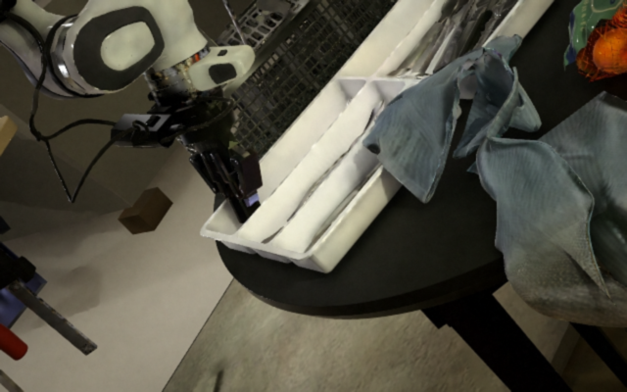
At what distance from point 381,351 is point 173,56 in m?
1.299

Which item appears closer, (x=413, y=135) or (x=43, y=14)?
(x=413, y=135)

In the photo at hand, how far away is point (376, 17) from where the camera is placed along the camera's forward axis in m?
2.236

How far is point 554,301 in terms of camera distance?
1.592 m

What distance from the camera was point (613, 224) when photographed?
155.0 cm

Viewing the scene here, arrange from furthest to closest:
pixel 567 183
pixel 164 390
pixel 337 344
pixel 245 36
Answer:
1. pixel 164 390
2. pixel 337 344
3. pixel 245 36
4. pixel 567 183

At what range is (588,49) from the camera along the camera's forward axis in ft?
5.616

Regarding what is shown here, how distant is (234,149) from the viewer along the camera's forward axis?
1.950 meters

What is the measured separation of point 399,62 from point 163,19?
321 mm

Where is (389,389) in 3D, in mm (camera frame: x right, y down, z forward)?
(141, 358, 2973)

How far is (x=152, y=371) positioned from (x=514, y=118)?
2.108 meters

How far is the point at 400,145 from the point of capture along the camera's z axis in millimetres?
1818

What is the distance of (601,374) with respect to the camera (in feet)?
8.552

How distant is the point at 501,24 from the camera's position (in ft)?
6.190

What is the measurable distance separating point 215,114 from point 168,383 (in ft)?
5.650

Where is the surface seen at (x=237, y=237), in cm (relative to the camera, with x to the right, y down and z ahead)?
(-9.2, 5.0, 193.9)

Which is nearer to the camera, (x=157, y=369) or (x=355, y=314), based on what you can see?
(x=355, y=314)
